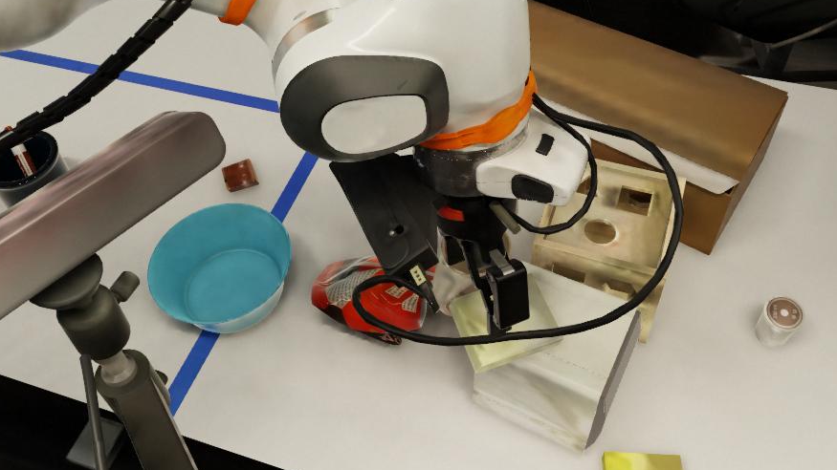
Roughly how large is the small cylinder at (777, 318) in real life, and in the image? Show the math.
Actual span ≈ 6.1 cm
Edge pixels: (758, 339), (796, 300)
Apparent span = √((796 - 758)² + (339 - 300)²) = 54 px
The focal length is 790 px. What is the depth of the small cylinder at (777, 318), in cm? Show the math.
Depth = focal length × actual span / apparent span = 790 × 6.1 / 54 = 89.2 cm
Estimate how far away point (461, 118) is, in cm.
53.7
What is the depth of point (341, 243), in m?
1.03
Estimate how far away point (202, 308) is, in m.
0.98
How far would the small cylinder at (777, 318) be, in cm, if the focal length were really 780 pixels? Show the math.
Depth = focal length × actual span / apparent span = 780 × 6.1 / 54 = 88.1 cm
